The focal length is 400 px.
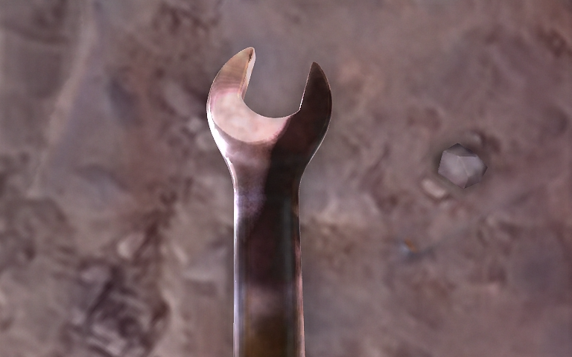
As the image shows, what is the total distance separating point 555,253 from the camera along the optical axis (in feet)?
0.404

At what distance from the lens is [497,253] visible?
0.123 metres

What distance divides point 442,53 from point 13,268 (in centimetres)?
14.8

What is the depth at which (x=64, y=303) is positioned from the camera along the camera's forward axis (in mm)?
120

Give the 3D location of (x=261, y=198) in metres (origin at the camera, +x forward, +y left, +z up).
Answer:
(0.091, 0.005, -0.004)

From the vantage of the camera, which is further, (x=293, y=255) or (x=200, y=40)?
(x=200, y=40)

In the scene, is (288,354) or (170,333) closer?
(288,354)

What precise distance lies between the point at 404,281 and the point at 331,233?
0.026 metres

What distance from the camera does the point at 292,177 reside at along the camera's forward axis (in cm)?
9.2

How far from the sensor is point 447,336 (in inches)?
4.67

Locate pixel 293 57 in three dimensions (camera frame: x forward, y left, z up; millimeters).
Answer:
(125, -2, 38)

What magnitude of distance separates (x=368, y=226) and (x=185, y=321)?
0.203ft

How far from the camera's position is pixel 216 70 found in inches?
5.26

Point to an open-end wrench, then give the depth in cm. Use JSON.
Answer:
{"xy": [272, 145], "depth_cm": 9.3}

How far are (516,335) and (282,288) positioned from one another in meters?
0.079

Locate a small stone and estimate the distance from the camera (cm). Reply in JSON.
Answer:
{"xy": [462, 166], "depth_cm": 12.0}

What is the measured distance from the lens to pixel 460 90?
12.7 centimetres

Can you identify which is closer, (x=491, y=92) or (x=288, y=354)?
(x=288, y=354)

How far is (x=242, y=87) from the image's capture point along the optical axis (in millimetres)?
96
